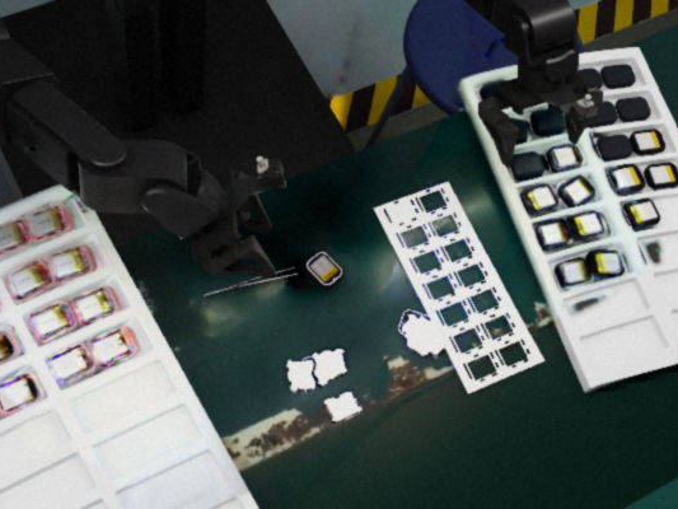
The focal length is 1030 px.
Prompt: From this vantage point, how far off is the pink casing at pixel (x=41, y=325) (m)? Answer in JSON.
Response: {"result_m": 1.19}

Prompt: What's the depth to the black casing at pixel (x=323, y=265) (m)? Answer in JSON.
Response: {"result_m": 1.33}

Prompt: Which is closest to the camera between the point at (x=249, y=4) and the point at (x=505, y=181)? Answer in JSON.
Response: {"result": "point at (x=505, y=181)"}

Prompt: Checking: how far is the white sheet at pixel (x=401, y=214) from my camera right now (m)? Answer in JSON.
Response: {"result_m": 1.39}

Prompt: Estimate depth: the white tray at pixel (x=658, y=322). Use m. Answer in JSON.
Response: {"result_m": 1.36}

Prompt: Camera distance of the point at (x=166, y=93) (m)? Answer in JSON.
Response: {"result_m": 1.99}

